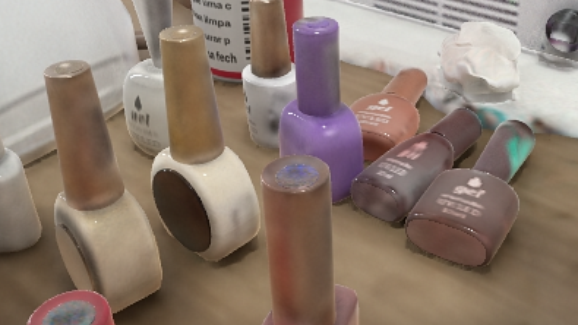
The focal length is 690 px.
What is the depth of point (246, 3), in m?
0.340
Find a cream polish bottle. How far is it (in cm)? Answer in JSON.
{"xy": [119, 268], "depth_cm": 20.8}
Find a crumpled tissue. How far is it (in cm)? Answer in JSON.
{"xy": [461, 54], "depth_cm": 32.7}
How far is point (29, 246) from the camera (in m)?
0.248
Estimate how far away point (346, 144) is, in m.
0.257
